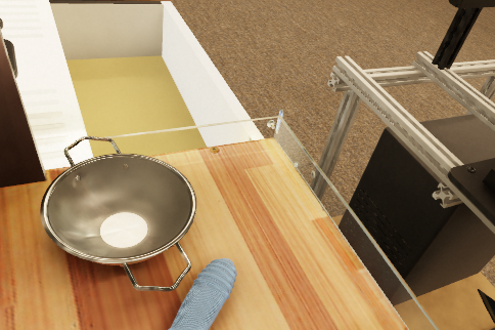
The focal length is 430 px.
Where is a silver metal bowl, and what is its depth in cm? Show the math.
Pixel: (100, 211)
Edges: (52, 181), (180, 239)
Span in pixels = sqrt((180 - 52)^2 + (239 - 181)^2) = 141 px
True span ≈ 9.4 cm
Distance from the camera = focal length * true span / span in pixels = 430 * 9.4 / 141 = 28.7 cm
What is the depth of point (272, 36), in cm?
178.8
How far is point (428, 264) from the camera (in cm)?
64.7
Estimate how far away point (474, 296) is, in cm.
77.5
